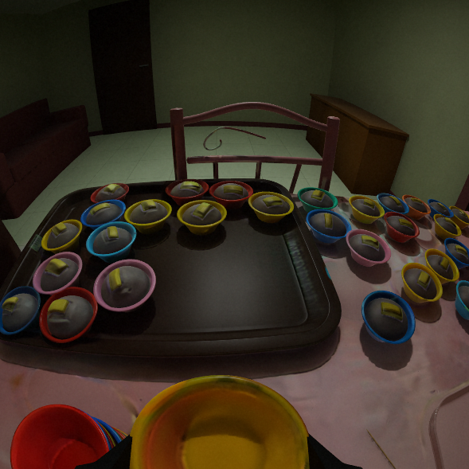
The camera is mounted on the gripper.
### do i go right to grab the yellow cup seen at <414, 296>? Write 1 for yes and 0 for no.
1

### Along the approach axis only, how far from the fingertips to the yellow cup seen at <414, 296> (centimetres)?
19.3

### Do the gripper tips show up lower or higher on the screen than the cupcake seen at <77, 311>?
lower

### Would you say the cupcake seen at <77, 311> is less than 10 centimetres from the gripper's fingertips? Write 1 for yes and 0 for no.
0

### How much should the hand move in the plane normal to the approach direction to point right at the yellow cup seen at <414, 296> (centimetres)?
right by 26.5, then up by 1.5

